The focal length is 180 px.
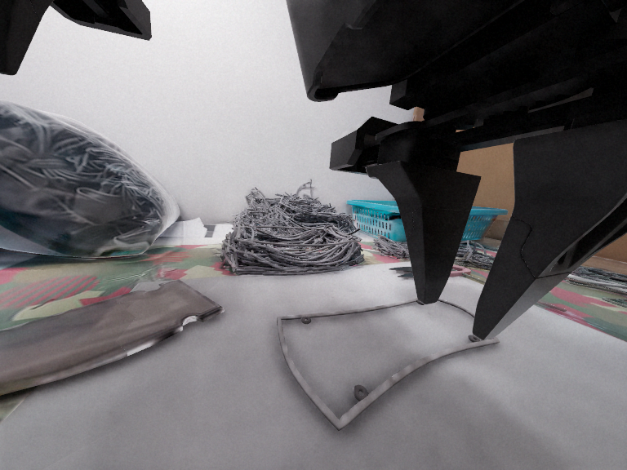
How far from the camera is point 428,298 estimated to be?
0.096m

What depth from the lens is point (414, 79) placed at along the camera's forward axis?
73 mm

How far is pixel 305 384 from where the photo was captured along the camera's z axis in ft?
0.230

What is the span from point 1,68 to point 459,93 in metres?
0.225

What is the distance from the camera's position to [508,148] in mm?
424

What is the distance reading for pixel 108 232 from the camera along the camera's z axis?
153mm

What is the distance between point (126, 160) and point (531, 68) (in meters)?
0.290

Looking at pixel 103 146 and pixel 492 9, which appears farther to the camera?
pixel 103 146

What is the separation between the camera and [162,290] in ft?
0.391

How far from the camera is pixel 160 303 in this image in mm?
106

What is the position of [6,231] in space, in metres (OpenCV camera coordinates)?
(-0.237, -0.003, 0.142)

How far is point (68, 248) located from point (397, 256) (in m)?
0.332

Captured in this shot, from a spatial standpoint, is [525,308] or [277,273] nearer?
[525,308]

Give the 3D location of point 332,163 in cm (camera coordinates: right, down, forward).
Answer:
(1.4, -5.3, 13.6)

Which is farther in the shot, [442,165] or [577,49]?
[442,165]

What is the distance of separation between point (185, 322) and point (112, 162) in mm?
177

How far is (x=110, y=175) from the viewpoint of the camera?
16.1cm

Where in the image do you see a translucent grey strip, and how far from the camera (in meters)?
(103,339), 0.078 meters
